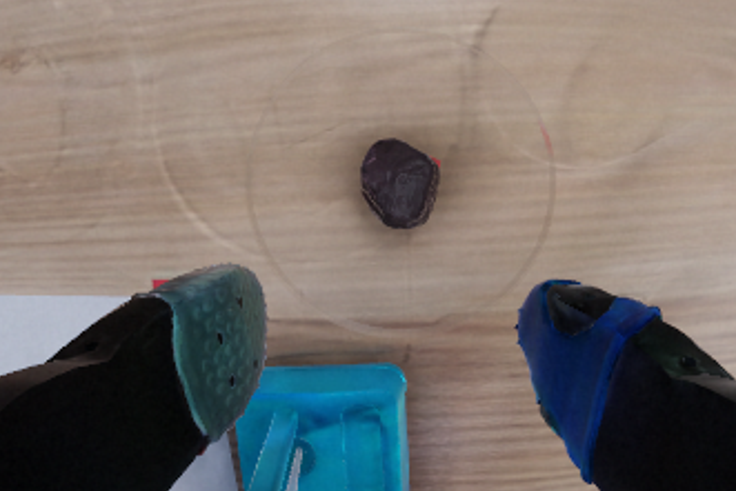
What's the camera's distance to the clear petri dish at column 470, row 107? I need it in millimeters. Return JSON. Answer: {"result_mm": 200}
Set the gripper width for the brown mineral at column 388, row 194: how wide is it? I need it in millimeters. Return JSON. Answer: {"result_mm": 24}
How far is the brown mineral at column 388, row 194 from where the picture was taken? I need it in millimeters. Return JSON. Answer: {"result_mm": 184}
